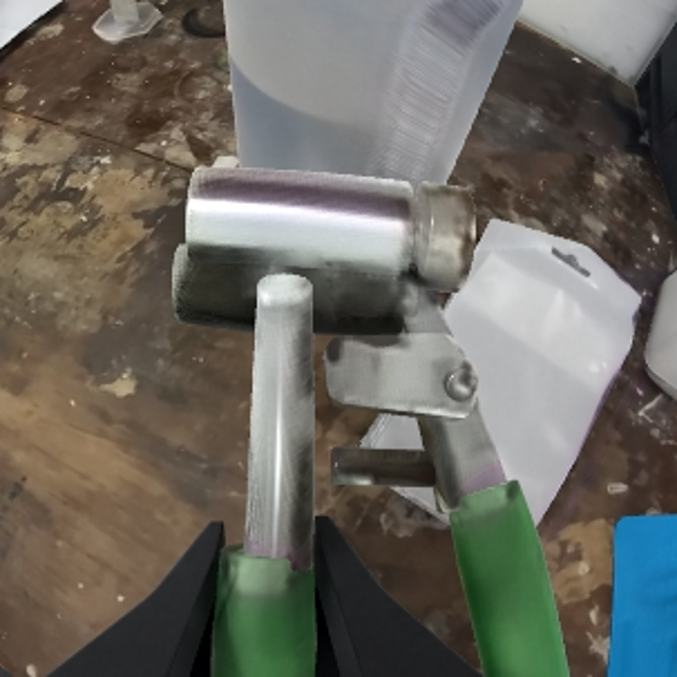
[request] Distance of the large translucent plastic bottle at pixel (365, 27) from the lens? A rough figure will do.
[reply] 11 centimeters
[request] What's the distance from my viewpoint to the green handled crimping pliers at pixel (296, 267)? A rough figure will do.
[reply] 11 centimeters
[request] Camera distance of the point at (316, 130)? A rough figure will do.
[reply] 14 centimeters
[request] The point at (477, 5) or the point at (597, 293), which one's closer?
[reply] the point at (477, 5)
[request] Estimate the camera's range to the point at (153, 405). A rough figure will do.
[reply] 24 centimeters
